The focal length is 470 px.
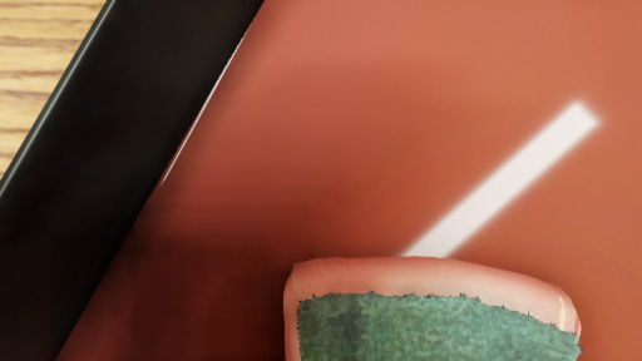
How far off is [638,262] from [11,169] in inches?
4.61

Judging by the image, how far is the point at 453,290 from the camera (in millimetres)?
85

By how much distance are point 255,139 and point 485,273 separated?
0.057m

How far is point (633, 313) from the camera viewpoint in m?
0.096

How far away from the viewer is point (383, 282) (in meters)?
0.089

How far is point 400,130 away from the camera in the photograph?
0.342ft

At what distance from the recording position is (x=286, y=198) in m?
0.105

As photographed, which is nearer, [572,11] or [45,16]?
[572,11]

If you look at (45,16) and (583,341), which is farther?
(45,16)

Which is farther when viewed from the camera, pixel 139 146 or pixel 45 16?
pixel 45 16

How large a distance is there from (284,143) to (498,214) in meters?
0.049

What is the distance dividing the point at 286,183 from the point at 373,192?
0.019 m

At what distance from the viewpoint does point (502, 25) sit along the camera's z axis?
0.105m

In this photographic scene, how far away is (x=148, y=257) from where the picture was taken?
0.106 m

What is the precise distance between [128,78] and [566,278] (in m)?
0.095

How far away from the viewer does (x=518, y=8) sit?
10.5 centimetres

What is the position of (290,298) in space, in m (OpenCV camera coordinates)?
(-0.006, 0.023, 0.092)

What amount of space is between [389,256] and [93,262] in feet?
0.206

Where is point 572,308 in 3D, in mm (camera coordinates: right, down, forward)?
(48, 24, 89)

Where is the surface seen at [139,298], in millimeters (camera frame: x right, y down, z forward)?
(-40, 26, 105)

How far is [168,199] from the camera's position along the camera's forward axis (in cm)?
10.7
